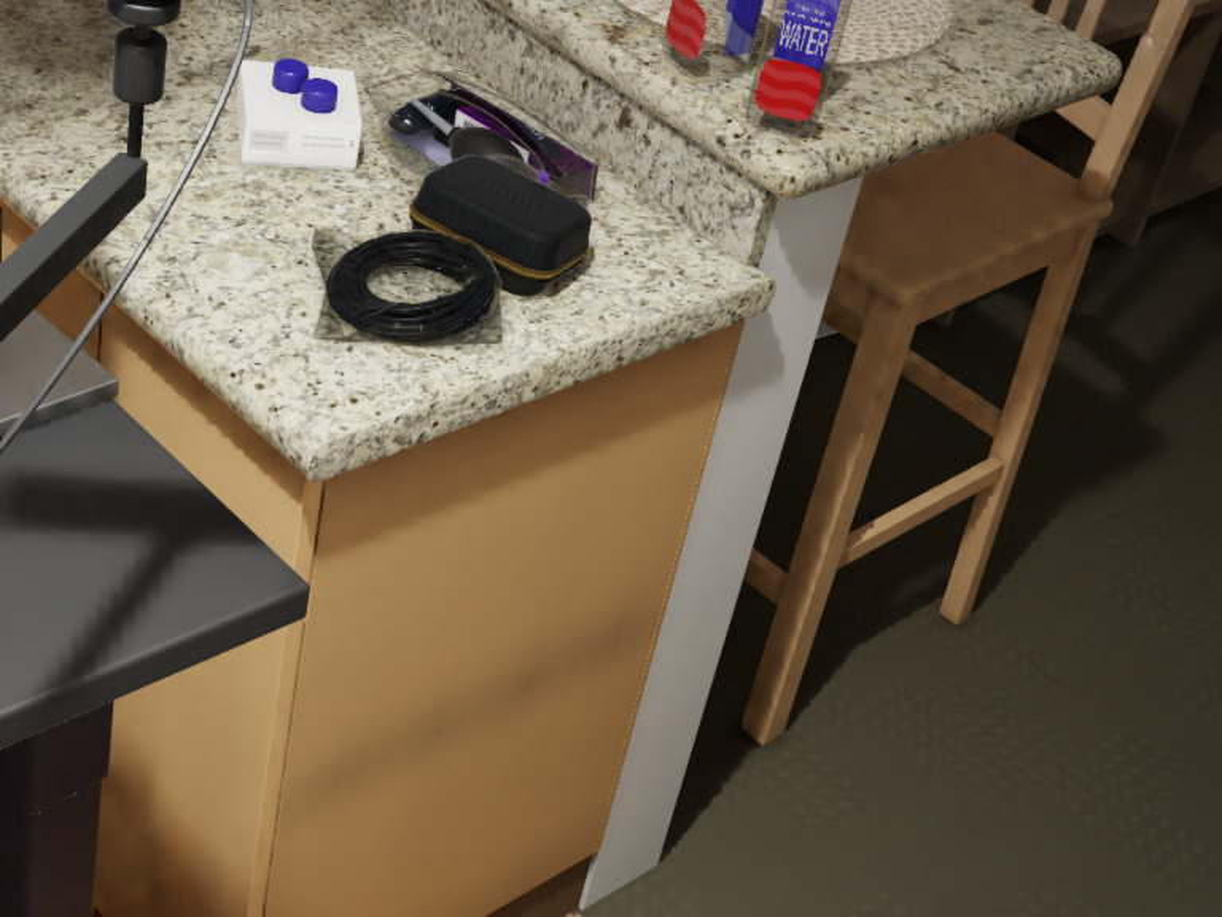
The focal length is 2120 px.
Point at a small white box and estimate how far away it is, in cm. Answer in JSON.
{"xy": [334, 140], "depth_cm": 180.0}
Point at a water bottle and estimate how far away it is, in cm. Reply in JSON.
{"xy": [813, 26], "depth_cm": 171.1}
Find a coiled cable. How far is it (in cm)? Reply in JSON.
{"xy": [420, 292], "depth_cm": 165.0}
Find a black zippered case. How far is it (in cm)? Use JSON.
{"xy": [544, 241], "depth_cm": 168.5}
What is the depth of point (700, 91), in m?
1.816
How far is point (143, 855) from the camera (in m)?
1.968
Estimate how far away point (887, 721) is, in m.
2.685
